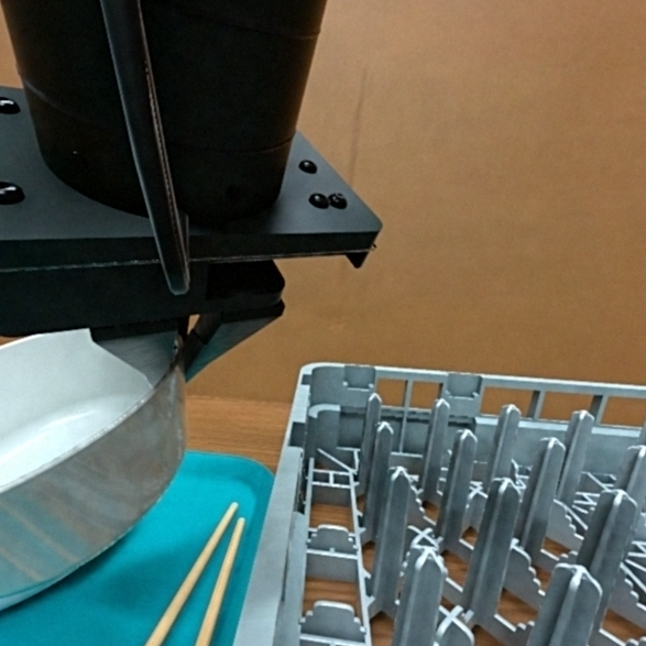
Give the depth of the grey dishwasher rack at (526, 497) relative to the camera.
=> Approx. 0.24 metres.
Please report the distance between the lens and the point at (289, 375).
=> Approx. 0.48 metres.
What depth does the camera see the point at (472, 524) at?
=> Approx. 0.27 metres.
Depth check: which is nearer the camera, the point at (359, 636) or the point at (317, 464)?
=> The point at (359, 636).
Find the distance between the point at (323, 267) and the camera.
=> Approx. 0.46 metres.
Estimate the camera's range to the point at (636, 523).
=> Approx. 0.23 metres.
Compute the depth of the point at (95, 643) in camera coordinates.
=> Approx. 0.15 metres.
